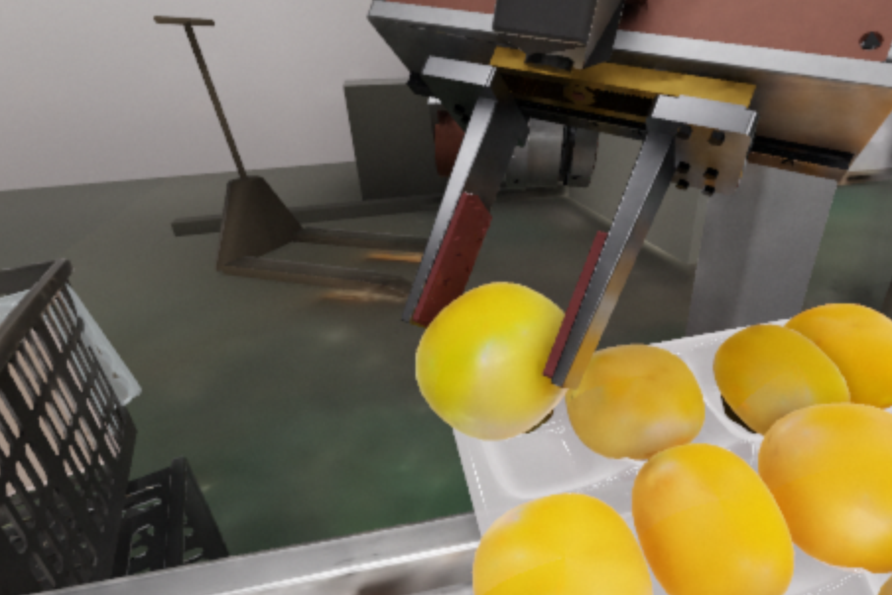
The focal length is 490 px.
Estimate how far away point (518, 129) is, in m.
0.168
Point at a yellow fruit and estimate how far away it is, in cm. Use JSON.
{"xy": [507, 387], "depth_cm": 13.5}
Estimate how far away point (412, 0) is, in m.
0.154
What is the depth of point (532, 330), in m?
0.139
